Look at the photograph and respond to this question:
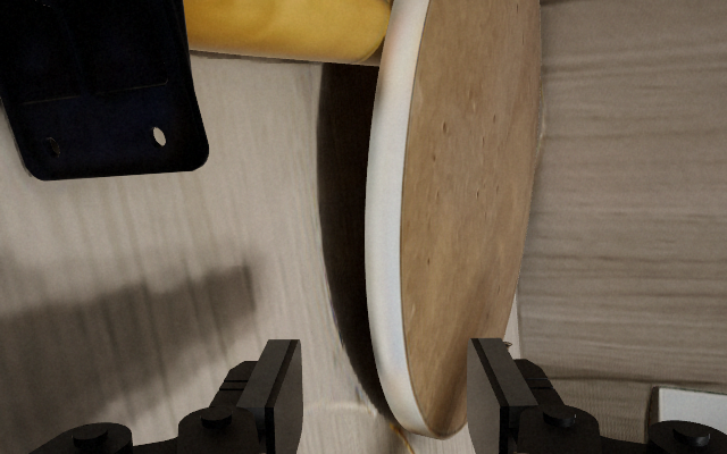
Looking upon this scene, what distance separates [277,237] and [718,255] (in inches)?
13.62

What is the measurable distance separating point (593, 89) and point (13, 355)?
1.347 feet

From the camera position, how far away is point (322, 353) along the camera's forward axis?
27.6cm

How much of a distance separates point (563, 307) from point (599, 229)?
67 millimetres

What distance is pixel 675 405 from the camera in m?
0.504

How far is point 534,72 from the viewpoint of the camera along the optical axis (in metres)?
0.455

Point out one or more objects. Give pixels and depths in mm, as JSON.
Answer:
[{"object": "round tabletop", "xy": [439, 92], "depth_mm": 270}]

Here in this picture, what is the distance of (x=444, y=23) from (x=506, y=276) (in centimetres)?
21.6

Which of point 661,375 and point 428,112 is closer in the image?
point 428,112

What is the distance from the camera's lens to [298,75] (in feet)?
0.851

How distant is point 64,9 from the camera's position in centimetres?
13.5

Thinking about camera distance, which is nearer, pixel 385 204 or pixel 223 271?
pixel 223 271

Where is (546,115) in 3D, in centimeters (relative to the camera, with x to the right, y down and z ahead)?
(12.8, -7.8, 48.9)

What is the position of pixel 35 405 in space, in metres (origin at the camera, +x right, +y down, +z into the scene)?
(-0.075, 0.041, 0.160)

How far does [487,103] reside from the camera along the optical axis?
1.135ft

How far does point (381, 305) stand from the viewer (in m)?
0.258

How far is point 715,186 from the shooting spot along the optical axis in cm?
45.6

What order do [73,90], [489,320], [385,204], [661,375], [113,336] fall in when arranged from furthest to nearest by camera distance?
[661,375]
[489,320]
[385,204]
[113,336]
[73,90]
